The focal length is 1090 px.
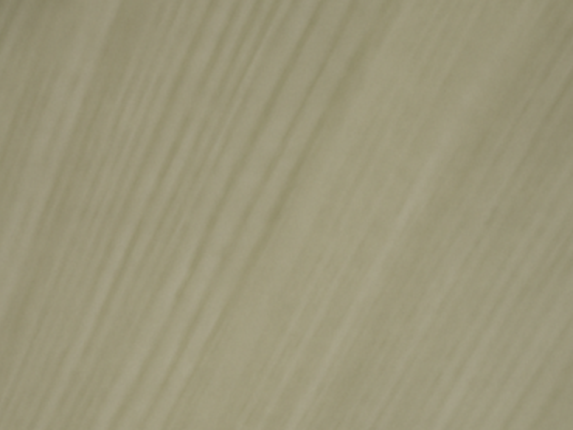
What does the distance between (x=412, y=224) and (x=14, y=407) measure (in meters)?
0.125

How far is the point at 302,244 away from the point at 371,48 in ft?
0.174

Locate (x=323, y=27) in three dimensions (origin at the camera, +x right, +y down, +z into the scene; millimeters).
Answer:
(9, -43, 251)

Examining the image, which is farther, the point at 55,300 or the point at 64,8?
the point at 55,300

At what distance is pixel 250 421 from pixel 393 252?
0.214 feet

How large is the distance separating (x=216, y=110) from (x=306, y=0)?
3.5 cm

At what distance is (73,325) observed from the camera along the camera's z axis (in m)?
0.293

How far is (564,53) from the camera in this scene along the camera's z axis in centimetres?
24.6

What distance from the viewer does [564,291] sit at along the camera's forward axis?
269 mm

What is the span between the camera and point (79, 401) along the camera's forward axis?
0.302 meters

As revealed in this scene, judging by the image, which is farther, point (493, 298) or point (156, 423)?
point (156, 423)

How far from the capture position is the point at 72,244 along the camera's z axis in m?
0.283

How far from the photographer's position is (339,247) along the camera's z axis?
0.273 metres

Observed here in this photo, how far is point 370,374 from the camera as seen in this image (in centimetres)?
28.6

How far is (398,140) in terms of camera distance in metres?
0.259

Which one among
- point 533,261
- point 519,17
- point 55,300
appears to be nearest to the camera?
point 519,17

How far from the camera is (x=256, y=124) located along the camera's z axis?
0.263m

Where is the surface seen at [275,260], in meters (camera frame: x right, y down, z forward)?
(-0.003, 0.011, 0.277)

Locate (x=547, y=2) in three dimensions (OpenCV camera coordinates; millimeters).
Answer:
(58, -47, 242)

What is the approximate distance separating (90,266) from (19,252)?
1.9 centimetres

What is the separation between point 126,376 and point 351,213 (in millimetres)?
79

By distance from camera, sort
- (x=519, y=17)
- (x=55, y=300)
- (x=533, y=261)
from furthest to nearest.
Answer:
(x=55, y=300) > (x=533, y=261) > (x=519, y=17)

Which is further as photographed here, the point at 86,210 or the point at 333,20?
the point at 86,210
